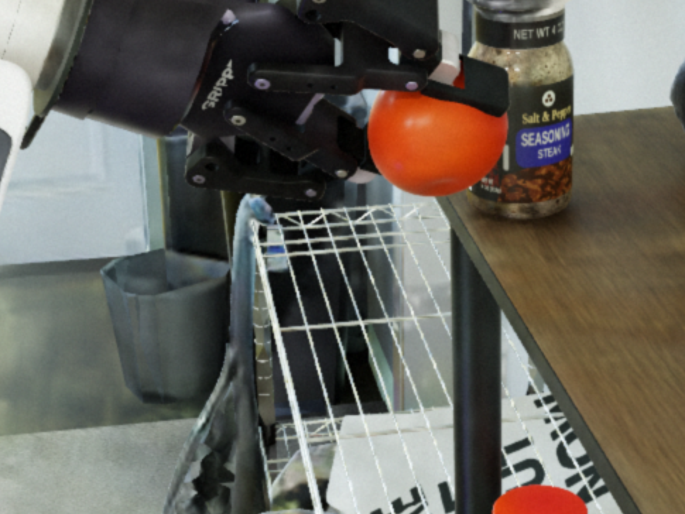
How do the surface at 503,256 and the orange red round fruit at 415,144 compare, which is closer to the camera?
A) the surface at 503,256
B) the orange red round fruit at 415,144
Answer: B
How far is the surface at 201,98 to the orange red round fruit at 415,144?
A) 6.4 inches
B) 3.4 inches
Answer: B
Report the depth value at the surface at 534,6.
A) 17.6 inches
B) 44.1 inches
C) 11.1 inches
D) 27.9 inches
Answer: D
